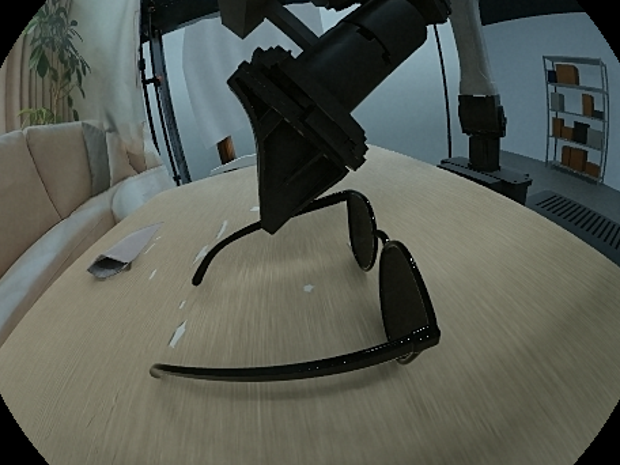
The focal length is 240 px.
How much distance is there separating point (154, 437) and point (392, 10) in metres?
0.30

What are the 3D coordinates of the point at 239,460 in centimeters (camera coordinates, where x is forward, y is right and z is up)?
(7.1, -3.1, -10.2)

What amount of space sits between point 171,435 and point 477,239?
0.27 meters

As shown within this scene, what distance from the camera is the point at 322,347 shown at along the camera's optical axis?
0.13 metres

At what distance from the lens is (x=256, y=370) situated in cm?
7.4

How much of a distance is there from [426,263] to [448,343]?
77mm

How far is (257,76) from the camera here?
0.381 ft

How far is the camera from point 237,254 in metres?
0.24

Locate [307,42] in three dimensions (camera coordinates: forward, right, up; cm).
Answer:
(12.5, -0.2, 12.5)

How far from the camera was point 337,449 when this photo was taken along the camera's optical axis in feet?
0.24

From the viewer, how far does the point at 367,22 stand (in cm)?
11.3

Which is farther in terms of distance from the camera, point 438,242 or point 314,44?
point 438,242

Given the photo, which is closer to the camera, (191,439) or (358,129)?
(191,439)

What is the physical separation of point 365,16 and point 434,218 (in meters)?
0.20

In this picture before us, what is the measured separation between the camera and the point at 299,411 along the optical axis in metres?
0.09

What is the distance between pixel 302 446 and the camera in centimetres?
7.6

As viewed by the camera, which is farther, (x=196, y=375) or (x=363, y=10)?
(x=363, y=10)
